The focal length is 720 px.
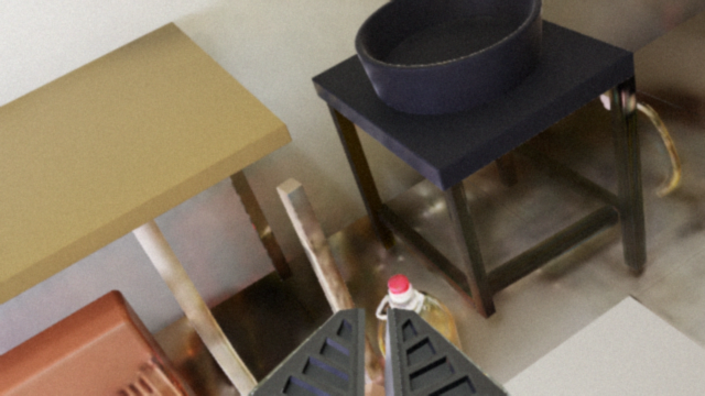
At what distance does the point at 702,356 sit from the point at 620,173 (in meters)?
0.971

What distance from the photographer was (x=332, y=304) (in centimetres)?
134.6

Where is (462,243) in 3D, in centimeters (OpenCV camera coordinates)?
(21.5, 9.0, 140.9)

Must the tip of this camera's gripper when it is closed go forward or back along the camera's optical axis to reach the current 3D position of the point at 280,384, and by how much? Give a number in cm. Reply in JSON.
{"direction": "back", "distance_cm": 2.0}

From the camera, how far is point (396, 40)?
5.056 ft

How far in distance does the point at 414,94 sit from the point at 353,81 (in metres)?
0.248

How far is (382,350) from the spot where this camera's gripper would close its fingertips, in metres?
1.374

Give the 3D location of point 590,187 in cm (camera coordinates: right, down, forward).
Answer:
(55.6, -2.4, 167.7)

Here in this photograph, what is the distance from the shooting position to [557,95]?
128.4 cm

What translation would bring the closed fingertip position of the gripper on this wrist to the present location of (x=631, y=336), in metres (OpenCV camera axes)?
(0.240, 0.091, 0.505)

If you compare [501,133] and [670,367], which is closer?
[670,367]

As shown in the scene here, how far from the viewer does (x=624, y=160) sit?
1.475 m

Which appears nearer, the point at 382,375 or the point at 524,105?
the point at 524,105

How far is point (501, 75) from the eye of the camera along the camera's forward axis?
1.298 metres

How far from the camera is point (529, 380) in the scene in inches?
24.58

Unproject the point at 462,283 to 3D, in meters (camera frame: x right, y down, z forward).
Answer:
(0.240, 0.187, 1.573)

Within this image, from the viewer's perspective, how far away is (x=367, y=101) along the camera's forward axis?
145.9cm

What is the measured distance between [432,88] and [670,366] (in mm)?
792

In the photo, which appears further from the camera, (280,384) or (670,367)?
(670,367)

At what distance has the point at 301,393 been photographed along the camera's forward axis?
10.4 centimetres

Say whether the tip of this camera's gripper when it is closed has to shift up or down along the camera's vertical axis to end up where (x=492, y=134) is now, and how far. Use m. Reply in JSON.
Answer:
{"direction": "up", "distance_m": 0.140}

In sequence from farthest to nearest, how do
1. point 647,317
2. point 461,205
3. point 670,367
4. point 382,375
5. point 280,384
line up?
point 382,375, point 461,205, point 647,317, point 670,367, point 280,384

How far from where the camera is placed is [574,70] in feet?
4.354

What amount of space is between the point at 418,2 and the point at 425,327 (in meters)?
1.502

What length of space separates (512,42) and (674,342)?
766 millimetres

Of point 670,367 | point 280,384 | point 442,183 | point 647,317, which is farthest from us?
point 442,183

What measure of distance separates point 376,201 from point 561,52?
63.4 centimetres
